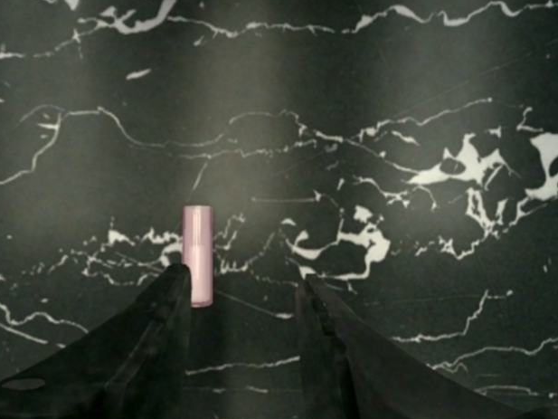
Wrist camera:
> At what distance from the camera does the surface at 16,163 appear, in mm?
About 214mm
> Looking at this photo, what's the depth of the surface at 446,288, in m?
About 0.228m
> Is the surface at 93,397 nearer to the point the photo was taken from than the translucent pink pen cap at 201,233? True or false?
True
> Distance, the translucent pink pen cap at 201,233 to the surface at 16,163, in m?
About 0.082m
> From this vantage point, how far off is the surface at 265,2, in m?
About 0.212m
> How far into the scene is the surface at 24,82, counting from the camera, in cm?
About 21.0cm
